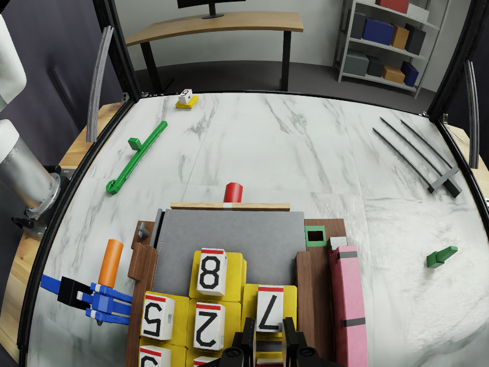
Prompt: From the fingertips, how far forward (along the gripper axis) is the pink bar near (x=343, y=278)? (in millimeters)
Response: Looks like 20 mm.

Prompt: How much should the claw move across and up or down to aim at the pink bar near (x=343, y=278)? (in millimeters)
Response: That's 63 mm right and 37 mm up.

